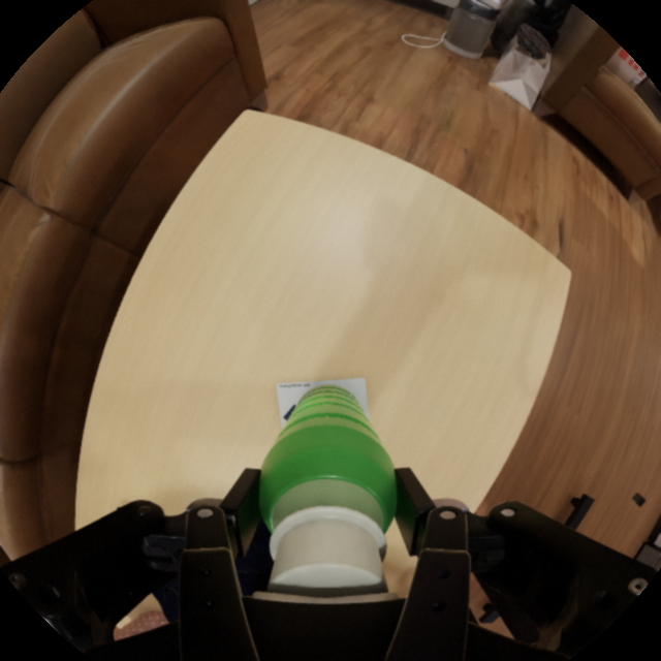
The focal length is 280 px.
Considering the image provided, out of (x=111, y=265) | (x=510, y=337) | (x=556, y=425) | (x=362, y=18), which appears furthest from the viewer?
(x=362, y=18)

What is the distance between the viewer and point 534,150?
752mm

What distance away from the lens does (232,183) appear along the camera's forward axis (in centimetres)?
27.8

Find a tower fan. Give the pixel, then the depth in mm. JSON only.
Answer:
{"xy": [464, 45], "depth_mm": 720}

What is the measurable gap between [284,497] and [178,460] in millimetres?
254

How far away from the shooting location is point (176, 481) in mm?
259

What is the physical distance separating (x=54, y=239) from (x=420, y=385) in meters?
0.65

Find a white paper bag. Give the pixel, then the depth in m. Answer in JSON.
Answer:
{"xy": [511, 71], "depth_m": 0.657}

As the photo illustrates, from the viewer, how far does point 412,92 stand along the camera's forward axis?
0.76 meters

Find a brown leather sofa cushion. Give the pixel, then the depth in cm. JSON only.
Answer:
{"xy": [129, 102], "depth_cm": 31.0}

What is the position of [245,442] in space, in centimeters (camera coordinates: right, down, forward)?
(-8.7, 11.5, 26.2)

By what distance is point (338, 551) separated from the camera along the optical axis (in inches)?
2.03

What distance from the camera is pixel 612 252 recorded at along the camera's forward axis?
0.73 meters

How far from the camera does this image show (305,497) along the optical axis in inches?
3.09

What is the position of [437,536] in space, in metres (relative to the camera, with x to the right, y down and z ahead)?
(0.027, 0.053, 0.055)

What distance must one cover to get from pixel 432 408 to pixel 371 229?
7.59 inches

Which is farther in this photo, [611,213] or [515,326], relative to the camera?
[611,213]

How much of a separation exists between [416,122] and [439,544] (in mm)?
1079

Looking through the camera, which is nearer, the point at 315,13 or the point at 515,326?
the point at 515,326

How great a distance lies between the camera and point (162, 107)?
15.24 inches
